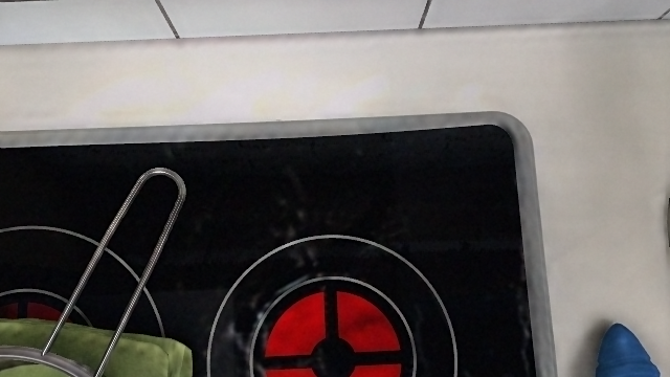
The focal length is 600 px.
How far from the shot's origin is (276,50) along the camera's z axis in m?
0.239

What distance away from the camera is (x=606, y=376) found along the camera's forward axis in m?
0.207

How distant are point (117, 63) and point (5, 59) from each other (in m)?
0.044

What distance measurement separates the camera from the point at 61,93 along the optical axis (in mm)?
235

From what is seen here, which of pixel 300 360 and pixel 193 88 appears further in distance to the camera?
pixel 193 88

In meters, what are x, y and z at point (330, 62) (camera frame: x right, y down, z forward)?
(-0.002, -0.050, 0.238)

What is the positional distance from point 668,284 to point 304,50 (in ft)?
0.541

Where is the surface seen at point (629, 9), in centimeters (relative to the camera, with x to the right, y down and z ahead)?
(11.5, -7.0, 23.4)

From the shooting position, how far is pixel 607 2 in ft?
0.744

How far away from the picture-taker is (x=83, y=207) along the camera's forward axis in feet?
0.730

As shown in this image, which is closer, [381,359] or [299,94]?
[381,359]

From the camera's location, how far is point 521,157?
227 mm

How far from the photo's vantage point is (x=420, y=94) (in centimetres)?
23.6

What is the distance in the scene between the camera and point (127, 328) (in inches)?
8.45

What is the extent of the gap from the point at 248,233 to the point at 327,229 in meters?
0.029

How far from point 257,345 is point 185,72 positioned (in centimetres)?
10.9
